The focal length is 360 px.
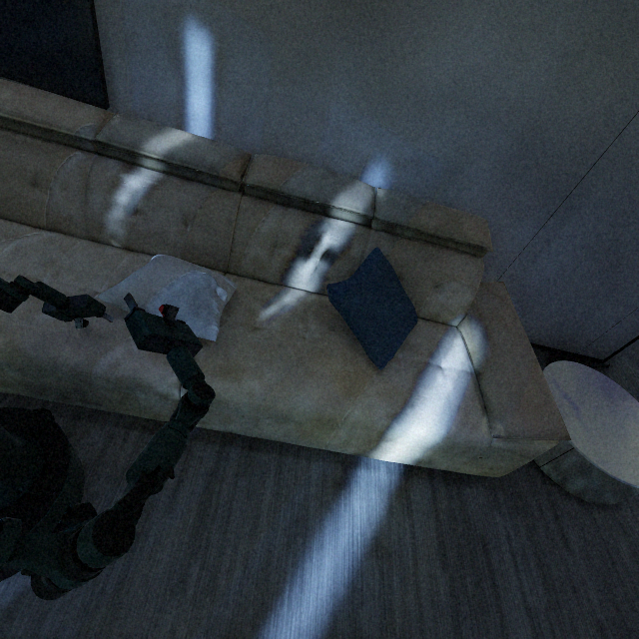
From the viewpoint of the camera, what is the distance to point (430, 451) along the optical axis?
153.7 cm

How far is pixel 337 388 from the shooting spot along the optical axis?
4.629 ft

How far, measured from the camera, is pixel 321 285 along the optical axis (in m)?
1.746

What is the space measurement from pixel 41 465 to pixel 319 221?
4.455 feet

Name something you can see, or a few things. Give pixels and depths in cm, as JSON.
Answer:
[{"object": "blue cushion", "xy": [392, 313], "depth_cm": 153.7}]

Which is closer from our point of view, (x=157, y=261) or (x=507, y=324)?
(x=157, y=261)

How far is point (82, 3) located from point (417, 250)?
1626mm

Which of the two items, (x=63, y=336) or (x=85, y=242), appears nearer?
(x=63, y=336)

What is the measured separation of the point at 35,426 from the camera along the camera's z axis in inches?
46.48

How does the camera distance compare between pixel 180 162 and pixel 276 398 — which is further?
pixel 180 162

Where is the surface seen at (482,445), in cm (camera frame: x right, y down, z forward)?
(66.8, 51.7, 147.2)

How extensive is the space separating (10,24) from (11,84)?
212 mm

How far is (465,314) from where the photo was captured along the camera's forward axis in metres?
1.840

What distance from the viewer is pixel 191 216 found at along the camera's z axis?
158.1 centimetres

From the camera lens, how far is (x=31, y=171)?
1.484 m

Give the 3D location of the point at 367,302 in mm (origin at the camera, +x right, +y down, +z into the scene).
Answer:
(200, -72, 1486)

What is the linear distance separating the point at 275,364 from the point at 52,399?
882 mm

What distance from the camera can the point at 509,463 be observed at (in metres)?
1.579
